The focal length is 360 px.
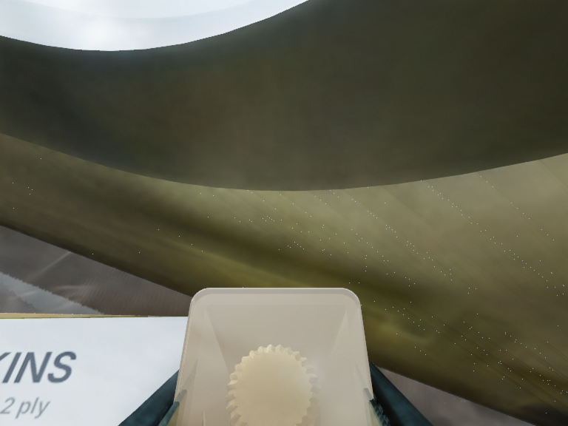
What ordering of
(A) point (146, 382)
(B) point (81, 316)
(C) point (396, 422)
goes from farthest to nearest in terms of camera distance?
(B) point (81, 316) → (A) point (146, 382) → (C) point (396, 422)

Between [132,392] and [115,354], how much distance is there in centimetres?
1.3

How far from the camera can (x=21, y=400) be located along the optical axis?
0.322ft

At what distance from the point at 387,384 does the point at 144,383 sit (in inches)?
2.63

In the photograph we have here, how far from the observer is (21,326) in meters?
0.112

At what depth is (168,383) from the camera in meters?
0.078

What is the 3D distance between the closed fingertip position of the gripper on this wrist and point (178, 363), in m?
0.031

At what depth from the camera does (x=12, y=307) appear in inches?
6.75

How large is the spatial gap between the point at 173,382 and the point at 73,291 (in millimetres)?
127

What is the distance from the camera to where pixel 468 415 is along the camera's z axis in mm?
145

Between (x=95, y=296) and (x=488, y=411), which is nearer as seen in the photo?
(x=488, y=411)

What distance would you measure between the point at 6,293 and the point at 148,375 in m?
0.122

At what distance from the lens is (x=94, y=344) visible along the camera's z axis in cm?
10.8

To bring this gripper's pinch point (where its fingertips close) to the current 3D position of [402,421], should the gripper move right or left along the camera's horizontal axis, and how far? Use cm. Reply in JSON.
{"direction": "right", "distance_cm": 2.3}

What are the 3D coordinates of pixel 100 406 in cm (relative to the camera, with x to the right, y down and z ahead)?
(-5.0, 5.2, 9.7)

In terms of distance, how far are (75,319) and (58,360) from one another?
12 mm

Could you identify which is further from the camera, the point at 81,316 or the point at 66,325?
the point at 81,316

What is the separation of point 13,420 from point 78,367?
1.8cm

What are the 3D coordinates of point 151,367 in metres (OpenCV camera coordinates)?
(-0.038, 0.045, 0.104)

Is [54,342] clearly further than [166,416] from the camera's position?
Yes

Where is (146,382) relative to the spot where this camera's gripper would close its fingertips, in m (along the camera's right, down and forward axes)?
(-0.037, 0.005, 0.010)

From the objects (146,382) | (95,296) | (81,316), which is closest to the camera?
(146,382)

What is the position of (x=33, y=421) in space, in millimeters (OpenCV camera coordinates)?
(-66, 55, 95)

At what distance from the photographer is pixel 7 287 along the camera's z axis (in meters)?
0.178

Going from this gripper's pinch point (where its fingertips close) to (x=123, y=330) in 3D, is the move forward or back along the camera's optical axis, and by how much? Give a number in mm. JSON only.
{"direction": "forward", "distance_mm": 19}

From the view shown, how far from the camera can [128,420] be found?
2.50 inches

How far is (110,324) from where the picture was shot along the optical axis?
112 mm
